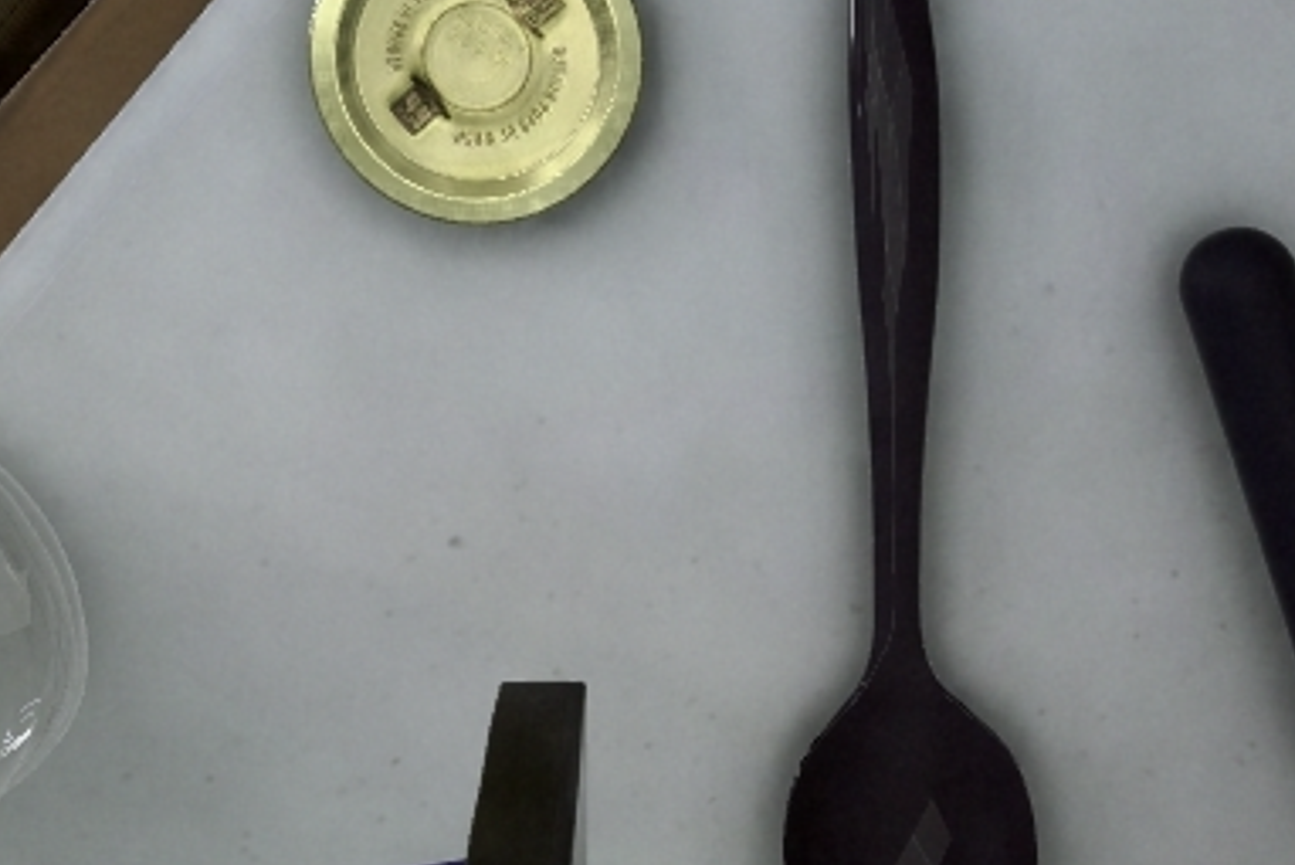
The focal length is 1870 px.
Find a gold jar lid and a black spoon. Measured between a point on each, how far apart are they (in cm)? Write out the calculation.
Gold jar lid: at (486, 18), depth ≈ 36.3 cm
Black spoon: at (862, 829), depth ≈ 40.3 cm
Gap across the image ≈ 18.6 cm
Depth gap = 40.3 - 36.3 = 4.0 cm
Distance = √(gap across the image² + depth gap²) = √(18.6² + 4.0²) = 19.0 cm
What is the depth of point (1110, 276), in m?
0.393
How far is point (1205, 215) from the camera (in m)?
0.392
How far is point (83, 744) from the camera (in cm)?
39.2
